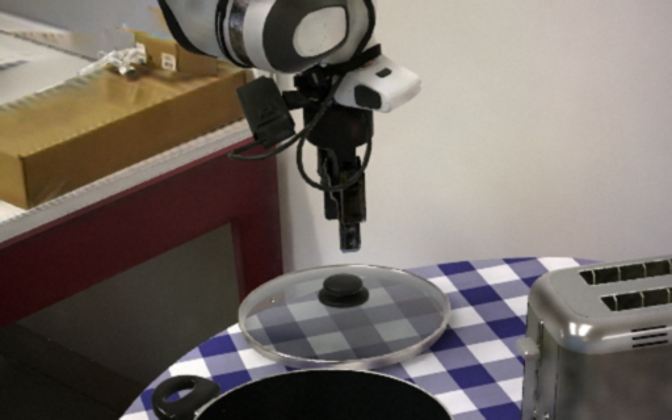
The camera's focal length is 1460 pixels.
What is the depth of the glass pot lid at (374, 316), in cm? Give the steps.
Actual size ≈ 24.5 cm
Endpoints: (237, 316), (450, 316)
Apparent size = 450 − 237 = 213 px
Distance = focal length × actual size / apparent size = 1460 × 24.5 / 213 = 167.9 cm
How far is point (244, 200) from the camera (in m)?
2.379
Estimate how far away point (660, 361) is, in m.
1.291
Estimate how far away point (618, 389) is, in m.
1.294
